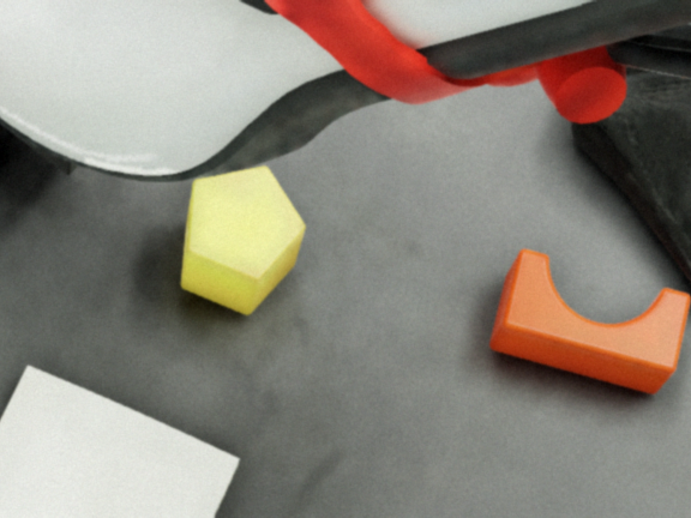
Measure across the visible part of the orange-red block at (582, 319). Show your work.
Real span ~ 6.2 cm
Opposite edges: (501, 297), (680, 346)
Span in the image = sqrt((680 - 501)**2 + (346 - 297)**2) = 186 px
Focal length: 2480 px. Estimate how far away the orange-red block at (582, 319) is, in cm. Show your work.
Distance = focal length * real span / span in the image = 2480 * 6.2 / 186 = 82.7 cm
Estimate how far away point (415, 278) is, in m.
0.872
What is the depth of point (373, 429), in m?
0.852
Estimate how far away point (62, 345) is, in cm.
85.3
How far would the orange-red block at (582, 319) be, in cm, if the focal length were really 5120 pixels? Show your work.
Distance = focal length * real span / span in the image = 5120 * 6.2 / 186 = 170.7 cm
